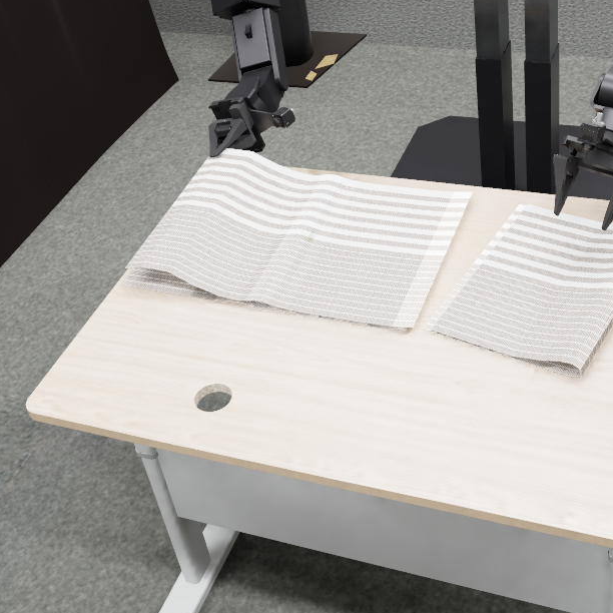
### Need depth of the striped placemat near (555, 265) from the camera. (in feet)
Roughly 4.9 ft from the viewpoint.

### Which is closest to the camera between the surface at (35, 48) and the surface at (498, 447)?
The surface at (498, 447) is nearer the lens.

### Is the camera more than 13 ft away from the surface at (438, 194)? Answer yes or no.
no

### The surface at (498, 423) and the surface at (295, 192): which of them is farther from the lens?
The farther one is the surface at (295, 192).

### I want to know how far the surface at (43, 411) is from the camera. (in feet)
It's 4.7 ft away.

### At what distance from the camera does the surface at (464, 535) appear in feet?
Somewhere near 5.1 ft.

